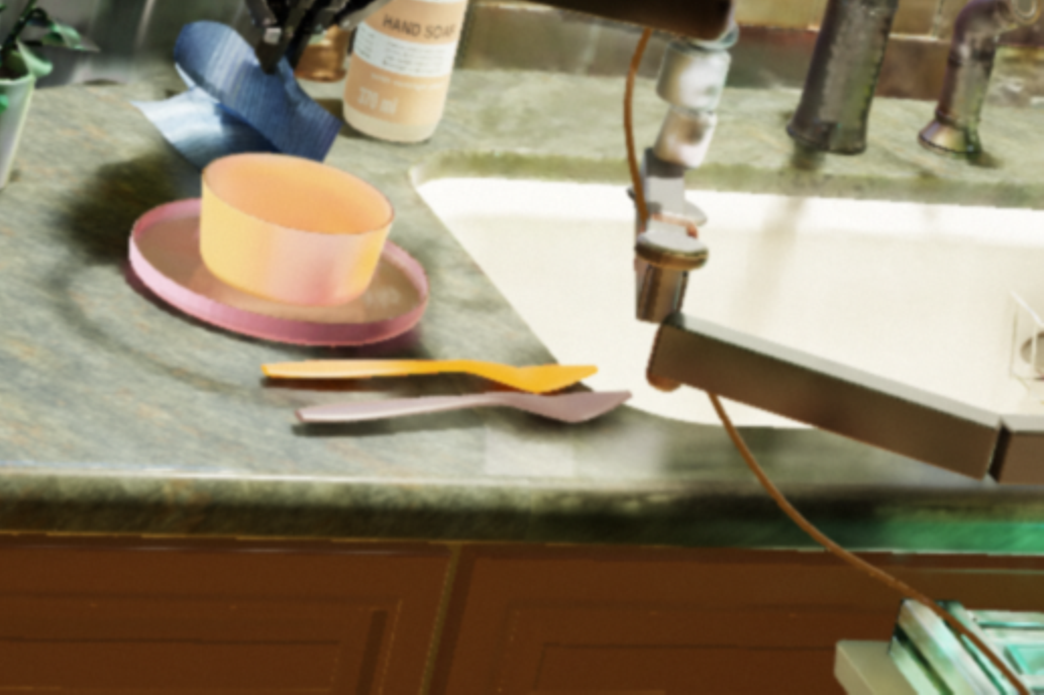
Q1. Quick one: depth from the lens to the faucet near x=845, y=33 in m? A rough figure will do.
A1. 3.0 meters

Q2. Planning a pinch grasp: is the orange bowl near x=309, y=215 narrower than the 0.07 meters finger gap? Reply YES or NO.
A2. NO

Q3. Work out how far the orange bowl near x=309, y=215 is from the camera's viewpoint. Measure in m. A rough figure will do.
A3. 2.6 meters

